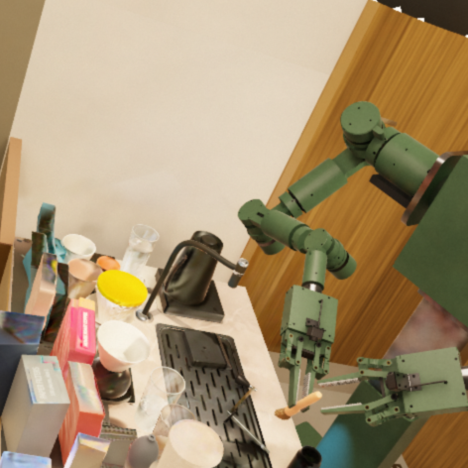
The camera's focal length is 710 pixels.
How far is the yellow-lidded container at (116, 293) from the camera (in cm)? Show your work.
Real span ≈ 10.2 cm
Edge pixels: (97, 298), (147, 292)
Apparent span = √((147 − 97)² + (298 − 292)²) = 50 px
Distance from the camera = focal length × real span ÷ apparent span = 710 × 10.2 ÷ 50 = 144.8 cm
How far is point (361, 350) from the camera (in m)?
2.905
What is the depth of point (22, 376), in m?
1.156
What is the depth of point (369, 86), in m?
2.232
